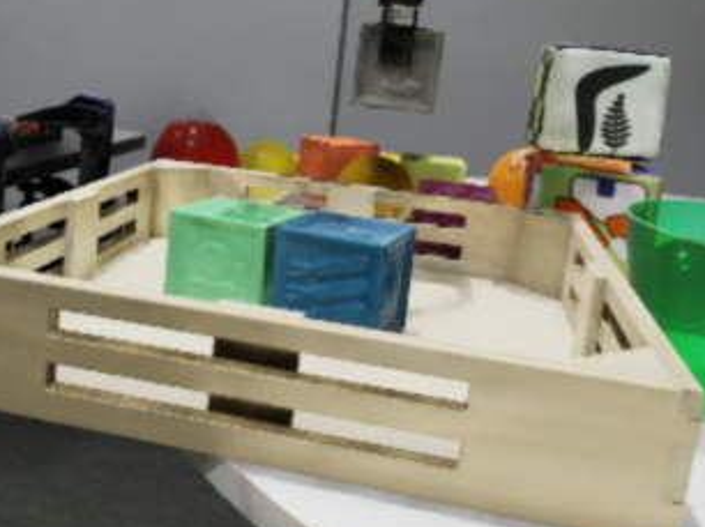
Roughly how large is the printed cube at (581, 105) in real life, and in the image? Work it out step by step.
Physical size ≈ 8.7 cm
Edges: (532, 99), (663, 117)
Apparent size = √((663 − 532)² + (117 − 99)²) = 132 px
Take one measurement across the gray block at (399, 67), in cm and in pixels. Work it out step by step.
Physical size ≈ 5.3 cm
Edges: (357, 62), (439, 73)
Apparent size = √((439 − 357)² + (73 − 62)²) = 83 px
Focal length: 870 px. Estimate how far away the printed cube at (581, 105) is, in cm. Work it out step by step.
Distance from the camera = focal length × physical size / apparent size = 870 × 8.7 / 132 = 57.3 cm
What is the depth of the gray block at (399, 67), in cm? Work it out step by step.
Distance from the camera = focal length × physical size / apparent size = 870 × 5.3 / 83 = 55.6 cm
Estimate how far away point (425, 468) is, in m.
0.287
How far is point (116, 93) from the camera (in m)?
1.757
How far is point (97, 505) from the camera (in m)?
1.599
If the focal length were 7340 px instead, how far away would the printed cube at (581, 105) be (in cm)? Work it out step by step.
Distance from the camera = focal length × physical size / apparent size = 7340 × 8.7 / 132 = 483.8 cm
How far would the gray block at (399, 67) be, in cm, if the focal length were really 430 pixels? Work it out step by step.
Distance from the camera = focal length × physical size / apparent size = 430 × 5.3 / 83 = 27.5 cm
